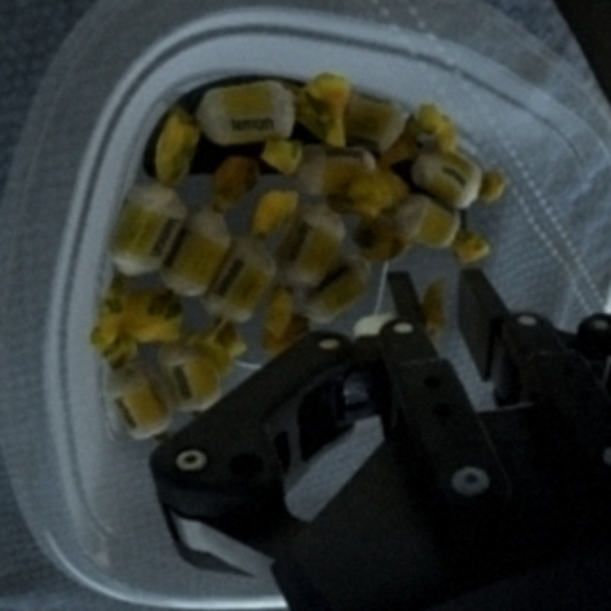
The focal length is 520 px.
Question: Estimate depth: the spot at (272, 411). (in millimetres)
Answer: Around 100 millimetres.

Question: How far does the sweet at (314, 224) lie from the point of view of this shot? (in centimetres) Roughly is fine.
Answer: Around 14 centimetres.

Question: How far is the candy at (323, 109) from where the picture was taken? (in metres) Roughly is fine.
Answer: Around 0.13 metres.

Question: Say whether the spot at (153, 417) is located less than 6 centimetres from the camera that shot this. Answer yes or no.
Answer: No.

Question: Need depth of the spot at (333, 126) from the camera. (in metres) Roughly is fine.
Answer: Around 0.14 metres.

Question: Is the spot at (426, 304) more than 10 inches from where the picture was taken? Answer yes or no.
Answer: No.

